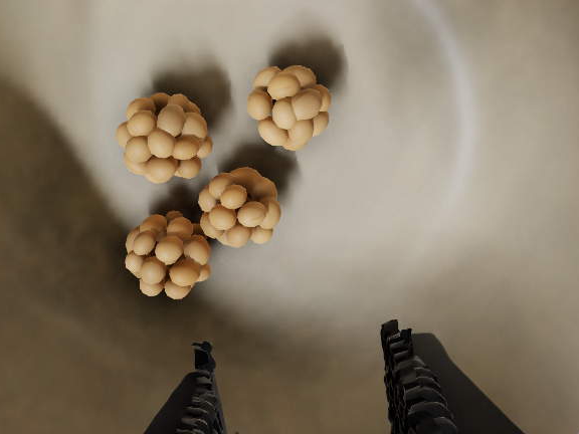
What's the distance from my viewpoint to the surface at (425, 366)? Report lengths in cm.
7.7
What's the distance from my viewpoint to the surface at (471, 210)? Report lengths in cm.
18.0
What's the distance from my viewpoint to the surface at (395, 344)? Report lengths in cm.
7.9
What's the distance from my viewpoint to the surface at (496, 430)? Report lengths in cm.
6.3
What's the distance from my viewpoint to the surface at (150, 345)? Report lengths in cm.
18.6
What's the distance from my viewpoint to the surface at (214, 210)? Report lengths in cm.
16.3
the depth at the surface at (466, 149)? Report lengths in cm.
17.7
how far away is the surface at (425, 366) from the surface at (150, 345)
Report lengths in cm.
12.4
